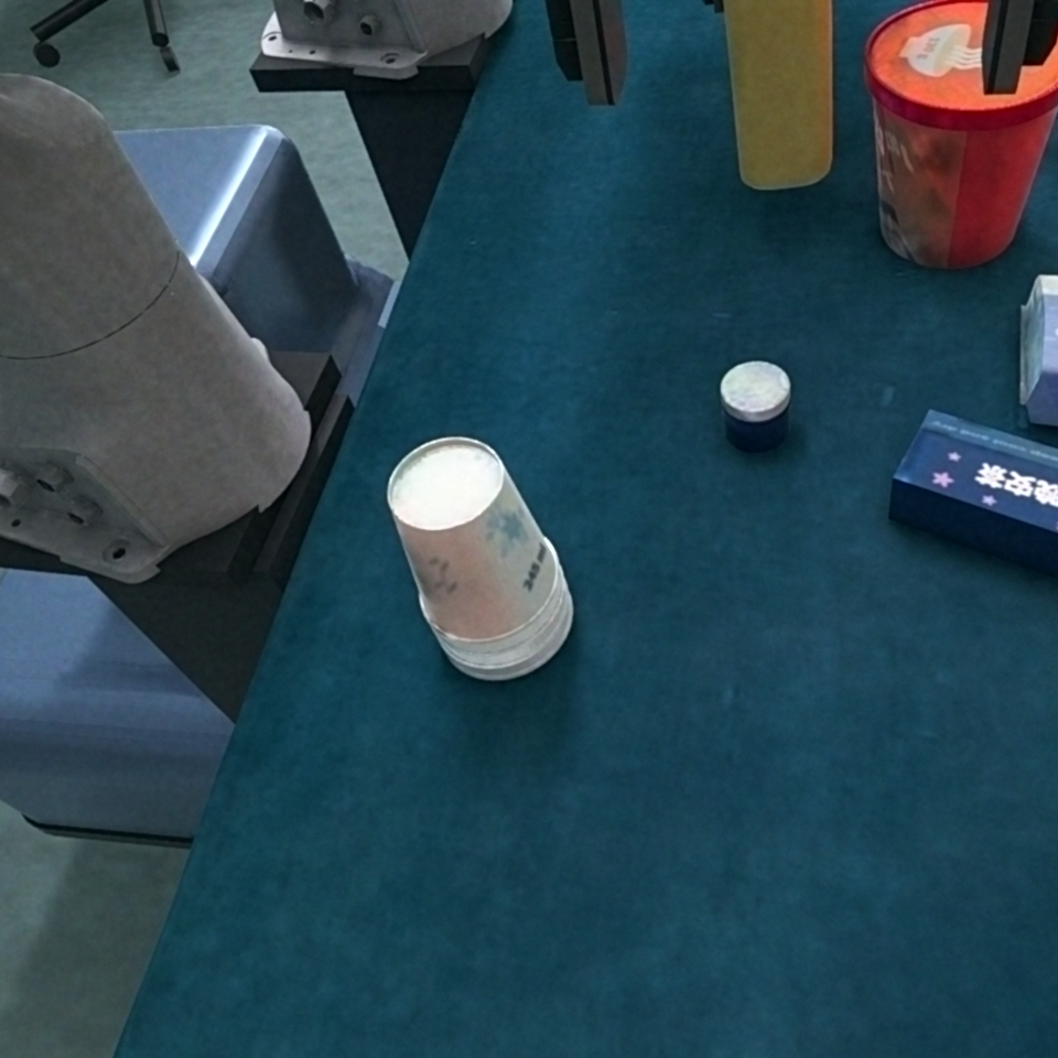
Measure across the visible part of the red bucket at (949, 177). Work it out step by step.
True span ≈ 9.0 cm
Edges: (878, 181), (1030, 188)
Apparent span = √((1030 - 878)² + (188 - 181)²) = 152 px
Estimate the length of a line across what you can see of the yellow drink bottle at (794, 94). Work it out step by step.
True span ≈ 5.9 cm
Edges: (733, 94), (832, 94)
Apparent span = 832 - 733 = 99 px
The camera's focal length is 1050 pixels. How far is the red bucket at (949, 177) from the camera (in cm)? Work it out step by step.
Depth = focal length × true span / apparent span = 1050 × 9.0 / 152 = 62.2 cm
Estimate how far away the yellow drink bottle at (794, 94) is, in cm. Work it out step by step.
Depth = focal length × true span / apparent span = 1050 × 5.9 / 99 = 62.6 cm
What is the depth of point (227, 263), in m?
0.765
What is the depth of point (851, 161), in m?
0.754
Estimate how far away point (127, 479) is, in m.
0.563
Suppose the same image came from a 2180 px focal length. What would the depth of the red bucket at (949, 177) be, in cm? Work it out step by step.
Depth = focal length × true span / apparent span = 2180 × 9.0 / 152 = 129.1 cm
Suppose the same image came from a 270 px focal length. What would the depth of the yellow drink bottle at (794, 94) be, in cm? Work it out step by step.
Depth = focal length × true span / apparent span = 270 × 5.9 / 99 = 16.1 cm
